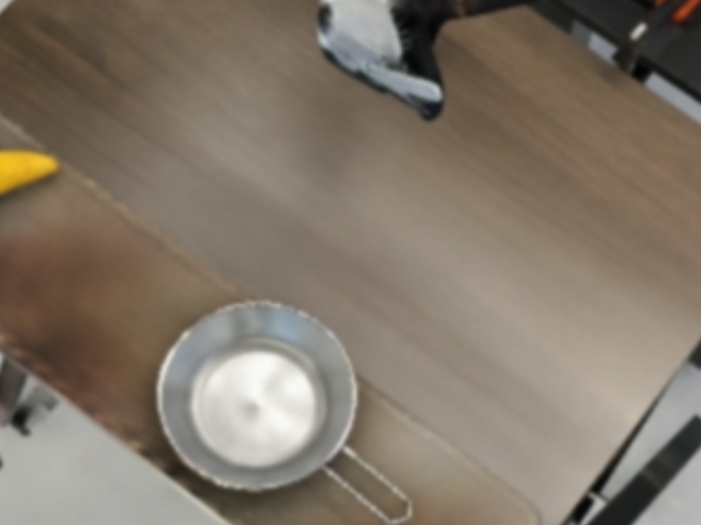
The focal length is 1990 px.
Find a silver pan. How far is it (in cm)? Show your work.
Location: (253, 367)
Edges: (275, 489), (314, 318)
Span in the image = √((314 - 275)² + (489 - 318)²) = 175 px
Real span ≈ 12.6 cm
Distance = focal length × real span / span in the image = 1990 × 12.6 / 175 = 143.3 cm
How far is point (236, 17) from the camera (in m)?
1.680
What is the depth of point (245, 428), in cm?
139.1
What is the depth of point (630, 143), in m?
1.660
